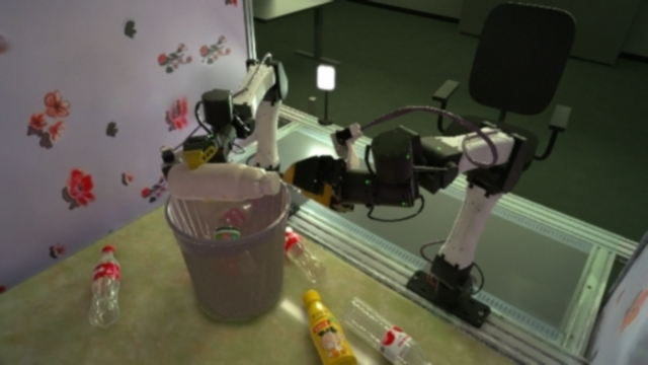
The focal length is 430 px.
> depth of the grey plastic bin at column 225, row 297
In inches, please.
Around 37 inches.
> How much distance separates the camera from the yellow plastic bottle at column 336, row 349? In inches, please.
Estimated at 34 inches.
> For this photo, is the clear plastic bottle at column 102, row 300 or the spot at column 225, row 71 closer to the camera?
The clear plastic bottle at column 102, row 300 is closer to the camera.
